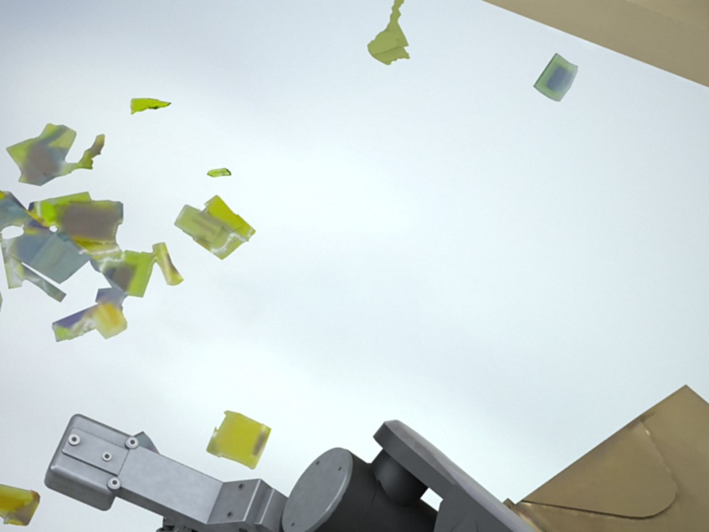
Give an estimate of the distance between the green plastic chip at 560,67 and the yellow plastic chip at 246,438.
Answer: 1.4 feet.
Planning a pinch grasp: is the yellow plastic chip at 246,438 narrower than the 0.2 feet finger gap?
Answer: Yes.
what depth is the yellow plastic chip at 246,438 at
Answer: 5.0 feet.
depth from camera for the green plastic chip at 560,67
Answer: 5.7 feet.
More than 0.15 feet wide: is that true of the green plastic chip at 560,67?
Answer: No.
